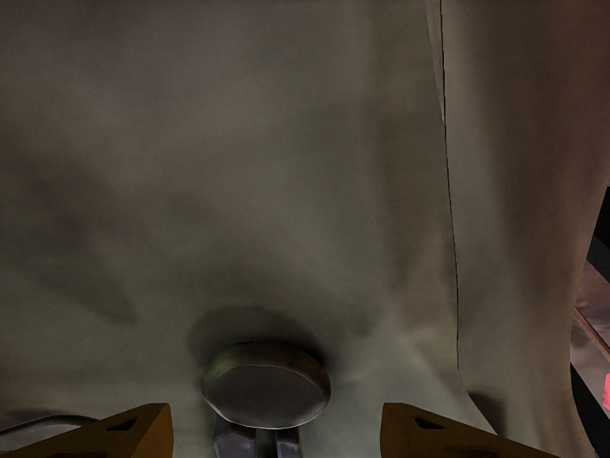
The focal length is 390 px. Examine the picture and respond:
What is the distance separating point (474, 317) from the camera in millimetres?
74

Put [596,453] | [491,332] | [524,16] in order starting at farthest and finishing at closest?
[596,453] → [491,332] → [524,16]

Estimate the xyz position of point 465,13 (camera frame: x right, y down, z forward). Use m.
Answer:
(0.019, -0.025, 0.047)

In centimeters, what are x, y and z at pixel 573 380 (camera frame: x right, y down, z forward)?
(45.4, 25.8, 68.8)

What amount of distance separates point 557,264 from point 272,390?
65mm

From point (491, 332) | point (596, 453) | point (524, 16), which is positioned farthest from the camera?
point (596, 453)

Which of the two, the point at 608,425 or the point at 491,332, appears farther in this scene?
the point at 608,425

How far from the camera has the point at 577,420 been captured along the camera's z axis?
10.8 centimetres

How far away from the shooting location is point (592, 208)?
0.211 feet

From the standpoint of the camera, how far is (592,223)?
0.216ft

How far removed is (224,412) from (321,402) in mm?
25

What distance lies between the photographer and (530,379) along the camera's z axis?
0.093 m

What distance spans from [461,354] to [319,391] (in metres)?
0.034

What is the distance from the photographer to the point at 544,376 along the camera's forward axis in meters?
0.094

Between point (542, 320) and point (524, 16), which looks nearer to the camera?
point (524, 16)

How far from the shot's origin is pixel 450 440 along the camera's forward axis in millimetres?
72

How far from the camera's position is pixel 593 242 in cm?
34.9

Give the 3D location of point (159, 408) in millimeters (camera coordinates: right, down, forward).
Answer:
(-32, 39, 82)

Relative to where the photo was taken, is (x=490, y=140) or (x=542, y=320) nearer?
(x=490, y=140)

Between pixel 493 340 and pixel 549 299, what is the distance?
0.013m

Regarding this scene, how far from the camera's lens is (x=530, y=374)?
0.092 meters

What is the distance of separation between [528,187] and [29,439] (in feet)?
0.492

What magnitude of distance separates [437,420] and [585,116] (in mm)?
61
